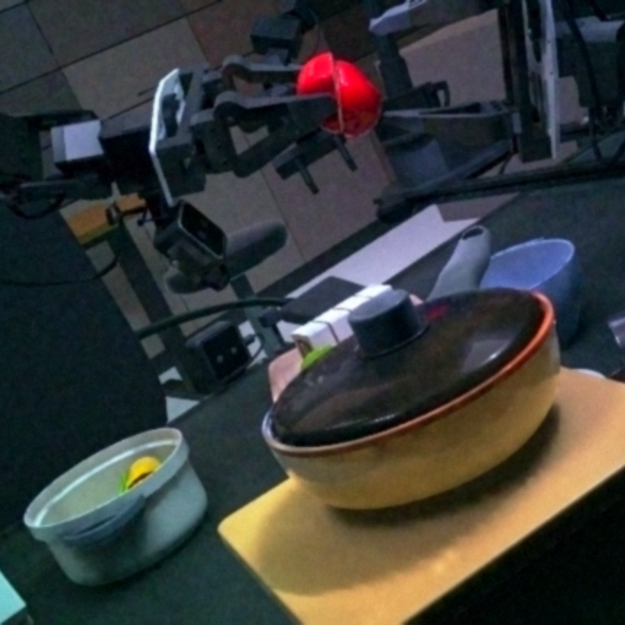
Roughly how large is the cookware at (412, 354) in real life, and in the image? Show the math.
Physical size ≈ 11.8 cm
Opposite edges: (262, 430), (538, 292)
Size in the image = √((538 - 262)² + (430 - 292)²) = 309 px
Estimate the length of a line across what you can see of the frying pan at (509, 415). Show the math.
Physical size ≈ 9.9 cm
Opposite edges: (307, 493), (559, 379)
Size in the image = √((559 - 307)² + (493 - 379)²) = 277 px
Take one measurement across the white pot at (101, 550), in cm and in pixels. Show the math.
Physical size ≈ 10.5 cm
Opposite edges: (51, 552), (192, 467)
Size in the image = √((192 - 51)² + (552 - 467)²) = 165 px
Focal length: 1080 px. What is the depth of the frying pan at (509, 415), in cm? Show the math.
Depth = focal length × physical size / size in the image = 1080 × 9.9 / 277 = 38.6 cm
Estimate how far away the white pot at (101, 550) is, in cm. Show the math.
Depth = focal length × physical size / size in the image = 1080 × 10.5 / 165 = 68.7 cm
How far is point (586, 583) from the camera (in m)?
0.362
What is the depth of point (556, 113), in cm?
74.0
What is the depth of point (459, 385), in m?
0.362
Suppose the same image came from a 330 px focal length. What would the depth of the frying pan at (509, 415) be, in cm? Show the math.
Depth = focal length × physical size / size in the image = 330 × 9.9 / 277 = 11.8 cm
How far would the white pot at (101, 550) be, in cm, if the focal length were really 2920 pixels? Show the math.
Depth = focal length × physical size / size in the image = 2920 × 10.5 / 165 = 185.8 cm
